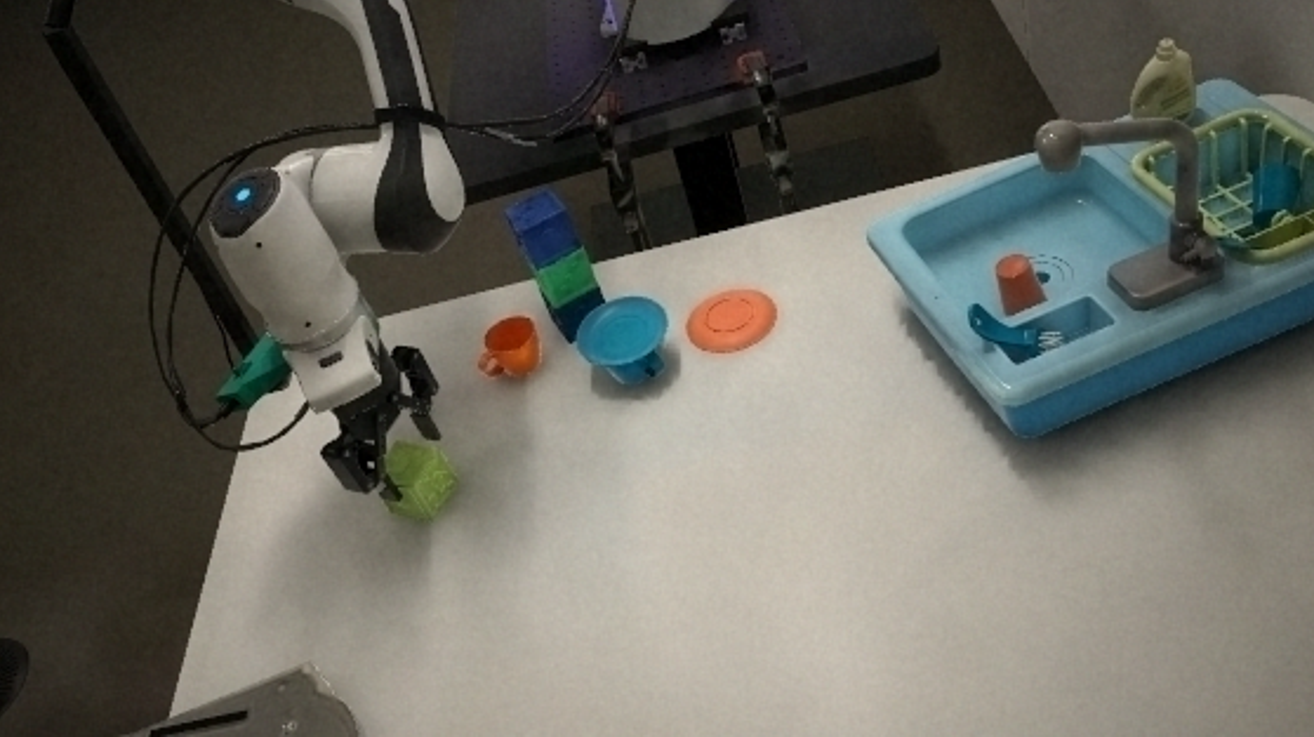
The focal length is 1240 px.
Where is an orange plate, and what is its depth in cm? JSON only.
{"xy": [740, 330], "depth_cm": 128.4}
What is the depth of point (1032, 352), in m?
1.040
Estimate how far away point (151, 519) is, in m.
2.377
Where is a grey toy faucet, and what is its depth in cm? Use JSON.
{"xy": [1197, 262], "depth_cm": 101.9}
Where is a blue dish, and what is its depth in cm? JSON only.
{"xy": [629, 319], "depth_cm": 129.1}
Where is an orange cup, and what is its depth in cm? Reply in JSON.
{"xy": [516, 347], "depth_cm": 137.5}
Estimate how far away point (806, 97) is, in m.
1.391
